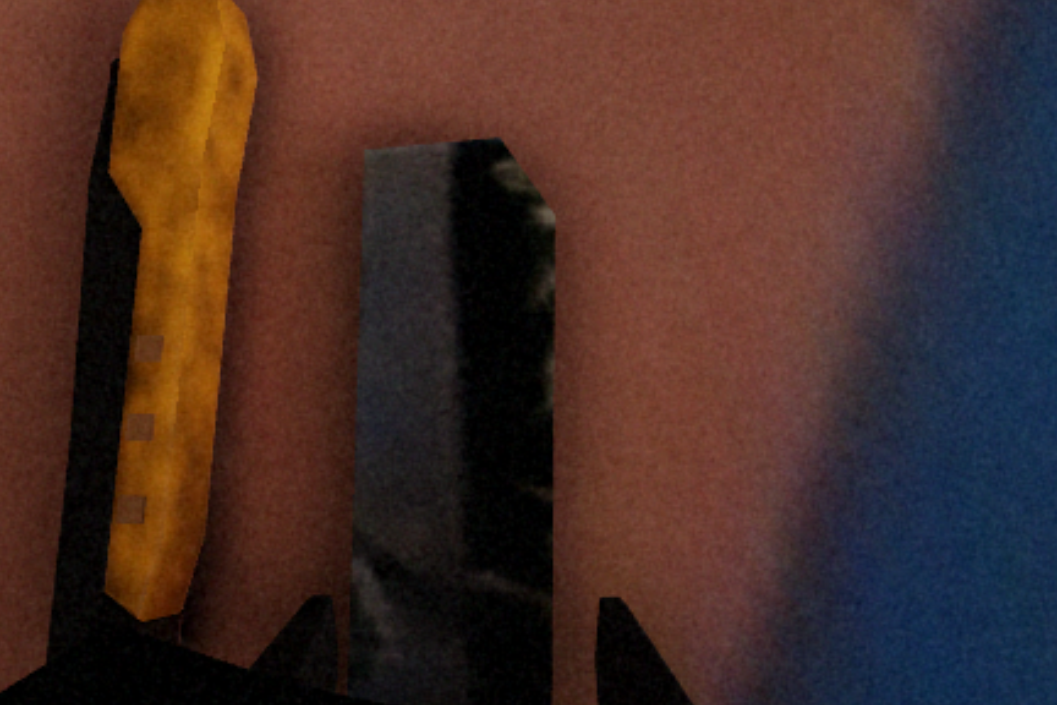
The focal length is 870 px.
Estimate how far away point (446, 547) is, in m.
0.132
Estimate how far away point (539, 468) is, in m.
0.134
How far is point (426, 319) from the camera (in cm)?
14.0
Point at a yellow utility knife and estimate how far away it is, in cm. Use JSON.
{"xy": [116, 493], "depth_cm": 13.0}
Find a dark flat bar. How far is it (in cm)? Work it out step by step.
Position in the image: (439, 241)
Endpoints: (354, 463), (552, 465)
Size in pixels = sqrt((552 - 354)**2 + (465 - 463)**2) = 198 px
Physical size ~ 3.1 cm
Distance = focal length * physical size / size in pixels = 870 * 3.1 / 198 = 13.6 cm
